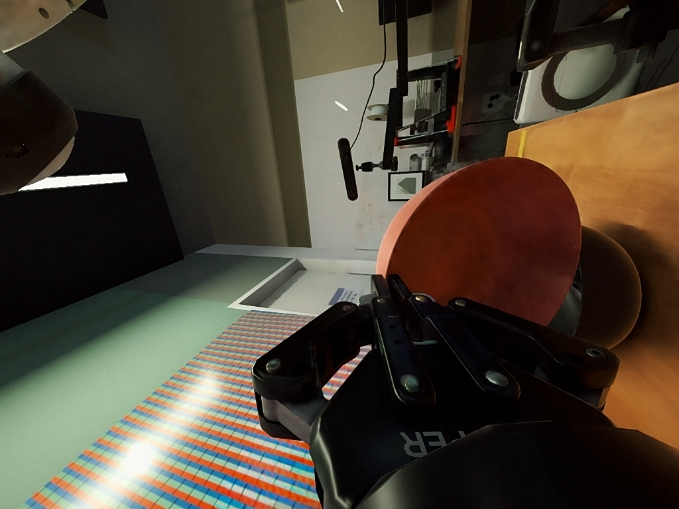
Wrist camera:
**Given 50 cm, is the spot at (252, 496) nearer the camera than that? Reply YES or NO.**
NO

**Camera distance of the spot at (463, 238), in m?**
0.237

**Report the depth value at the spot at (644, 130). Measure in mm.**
243

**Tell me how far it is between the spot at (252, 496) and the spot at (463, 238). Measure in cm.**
84.8

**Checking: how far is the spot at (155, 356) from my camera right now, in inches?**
48.7

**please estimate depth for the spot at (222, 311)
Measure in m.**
1.604

